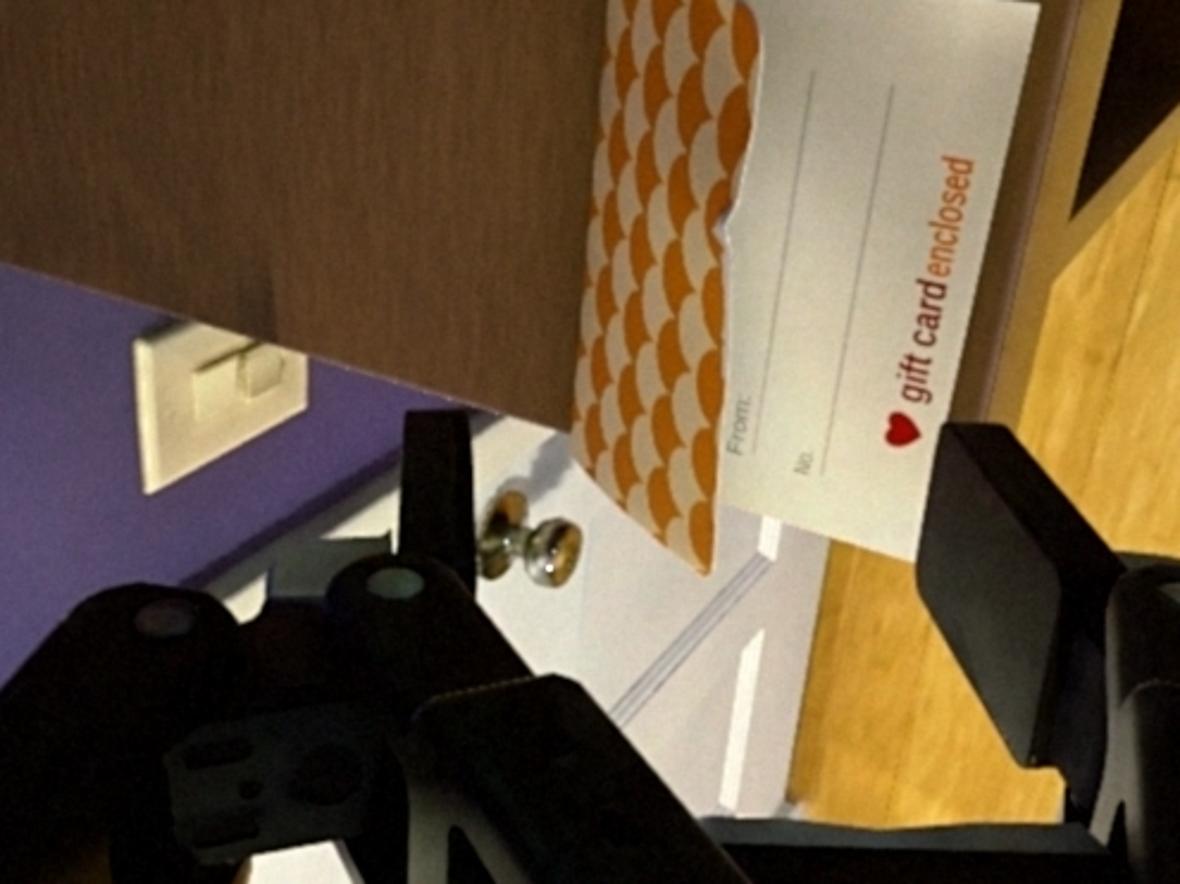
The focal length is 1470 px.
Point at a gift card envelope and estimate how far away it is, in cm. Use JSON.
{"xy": [764, 320], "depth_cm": 24.9}
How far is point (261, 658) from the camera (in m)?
0.12
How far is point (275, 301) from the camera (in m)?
0.31
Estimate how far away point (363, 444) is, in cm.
88.3
